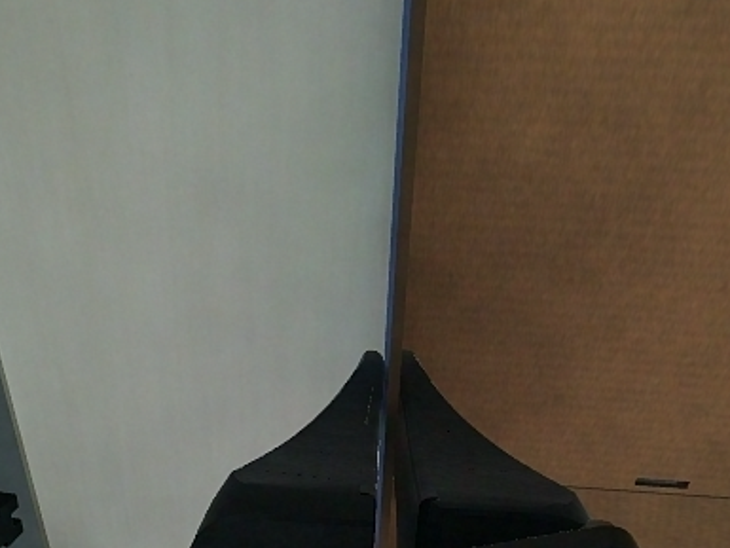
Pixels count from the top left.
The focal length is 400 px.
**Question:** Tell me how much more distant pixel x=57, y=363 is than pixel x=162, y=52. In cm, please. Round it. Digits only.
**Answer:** 5

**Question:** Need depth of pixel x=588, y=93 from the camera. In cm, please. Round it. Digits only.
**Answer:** 13

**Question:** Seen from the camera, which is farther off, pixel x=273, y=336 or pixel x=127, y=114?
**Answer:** pixel x=273, y=336

